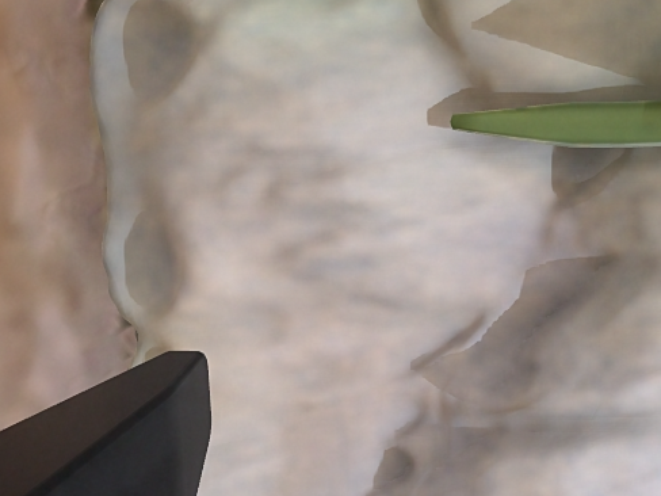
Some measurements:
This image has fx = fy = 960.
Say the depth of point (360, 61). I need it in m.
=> 0.14 meters
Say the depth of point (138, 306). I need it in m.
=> 0.16 meters
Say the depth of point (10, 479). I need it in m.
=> 0.07 meters
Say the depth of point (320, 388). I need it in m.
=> 0.16 meters
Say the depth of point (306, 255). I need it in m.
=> 0.15 meters
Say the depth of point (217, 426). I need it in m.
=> 0.16 meters
